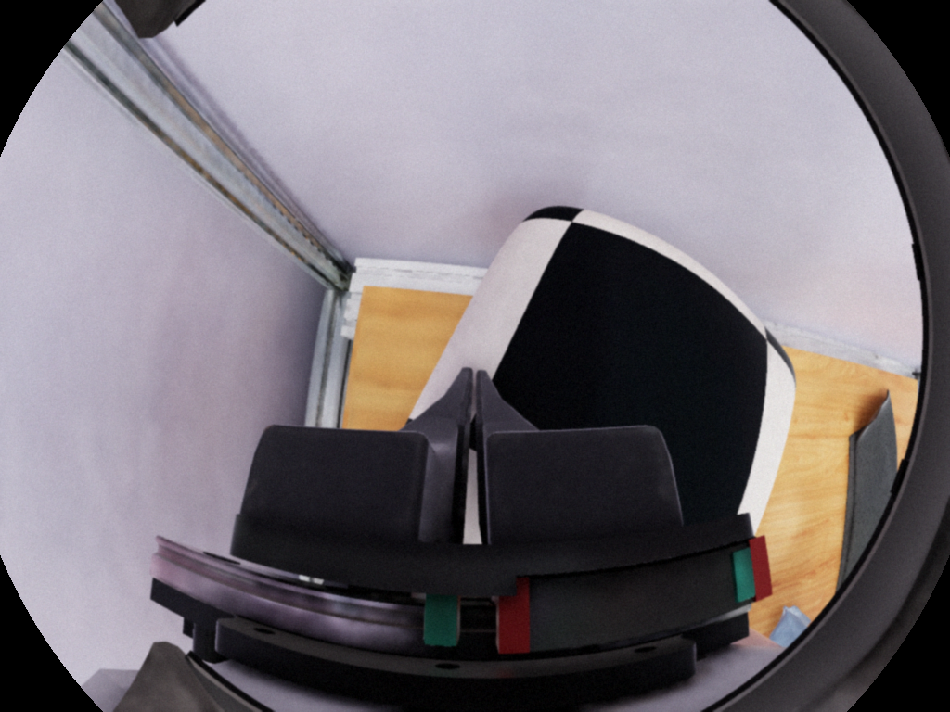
Q: fingertips to point [405, 75], forward component along the tool axis only? In inches, please. Return JSON.
A: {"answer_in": 3.9}
Q: What side-to-side motion aligns the claw with point [405, 75]? In inches, please. Return JSON. Use signs: + is right.
A: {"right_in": -1.3}
Q: Whether point [549, 84] is to the gripper's right. Return JSON.
A: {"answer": true}
Q: Should the hand be moved left or right to match up with point [574, 10]? Return JSON.
A: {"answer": "right"}
Q: Distance from the jaw tips to point [549, 84] along the approach axis? In inches, please. Return JSON.
A: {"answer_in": 3.7}
Q: Tool tip moves 2 inches along its heading. Still short of point [574, 10] afterwards? Return JSON.
A: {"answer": true}
